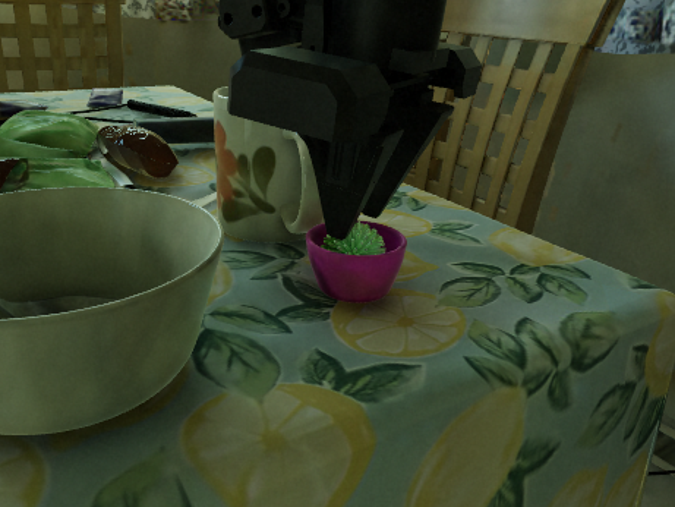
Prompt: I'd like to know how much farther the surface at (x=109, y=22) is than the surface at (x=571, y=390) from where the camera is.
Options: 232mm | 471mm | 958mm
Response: 958mm

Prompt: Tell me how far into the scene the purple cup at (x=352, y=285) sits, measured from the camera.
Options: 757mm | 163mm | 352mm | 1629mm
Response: 352mm

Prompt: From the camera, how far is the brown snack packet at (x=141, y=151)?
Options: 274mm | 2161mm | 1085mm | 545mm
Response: 545mm

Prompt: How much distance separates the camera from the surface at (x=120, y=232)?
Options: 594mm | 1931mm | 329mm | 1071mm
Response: 329mm

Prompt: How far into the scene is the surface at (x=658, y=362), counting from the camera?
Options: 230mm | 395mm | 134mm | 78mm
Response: 395mm

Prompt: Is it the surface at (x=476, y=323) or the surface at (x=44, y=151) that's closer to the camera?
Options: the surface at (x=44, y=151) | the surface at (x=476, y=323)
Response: the surface at (x=476, y=323)

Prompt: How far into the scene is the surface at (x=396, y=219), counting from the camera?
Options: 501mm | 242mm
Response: 501mm

